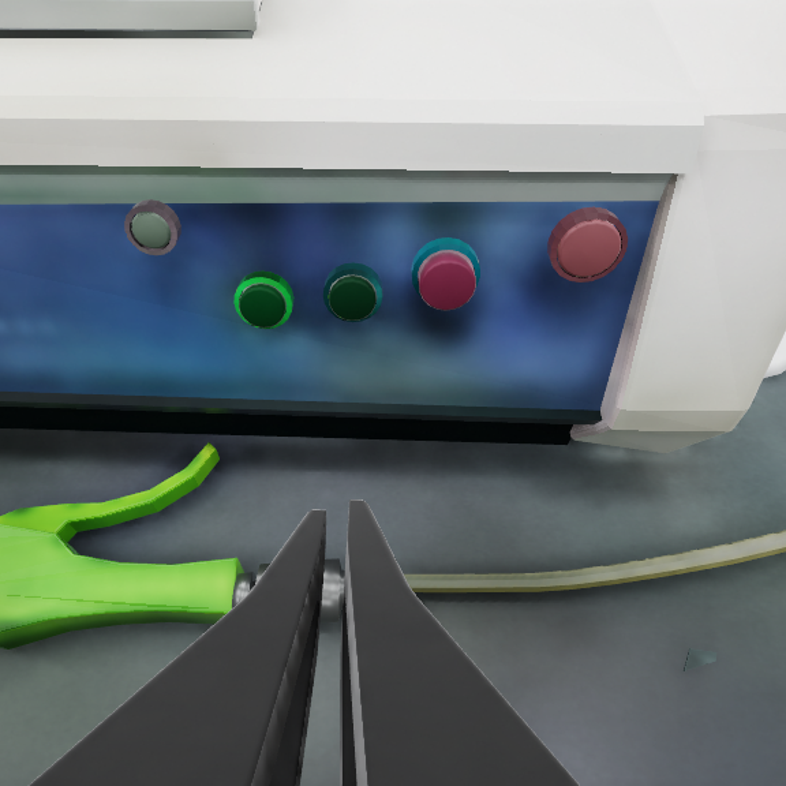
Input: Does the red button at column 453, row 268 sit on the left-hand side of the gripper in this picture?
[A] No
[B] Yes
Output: [A] No
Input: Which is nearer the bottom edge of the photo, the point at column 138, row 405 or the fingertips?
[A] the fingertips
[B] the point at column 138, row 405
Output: [A] the fingertips
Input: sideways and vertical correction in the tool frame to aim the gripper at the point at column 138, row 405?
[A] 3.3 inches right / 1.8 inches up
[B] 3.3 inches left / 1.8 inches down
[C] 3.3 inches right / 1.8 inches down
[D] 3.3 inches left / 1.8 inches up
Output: [B] 3.3 inches left / 1.8 inches down
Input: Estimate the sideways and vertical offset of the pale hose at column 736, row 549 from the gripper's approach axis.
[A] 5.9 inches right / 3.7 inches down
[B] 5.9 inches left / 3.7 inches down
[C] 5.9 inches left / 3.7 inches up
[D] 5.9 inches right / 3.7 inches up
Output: [A] 5.9 inches right / 3.7 inches down
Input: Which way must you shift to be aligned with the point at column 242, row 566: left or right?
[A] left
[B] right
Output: [A] left
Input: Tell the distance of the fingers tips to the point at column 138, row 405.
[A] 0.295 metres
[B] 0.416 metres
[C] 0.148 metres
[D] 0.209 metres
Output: [C] 0.148 metres
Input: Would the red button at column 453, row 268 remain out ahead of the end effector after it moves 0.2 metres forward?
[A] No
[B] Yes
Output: [A] No
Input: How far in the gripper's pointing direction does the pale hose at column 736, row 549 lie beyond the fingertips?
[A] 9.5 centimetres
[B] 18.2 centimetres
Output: [A] 9.5 centimetres
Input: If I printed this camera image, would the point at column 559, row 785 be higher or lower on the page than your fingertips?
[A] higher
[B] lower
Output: [B] lower
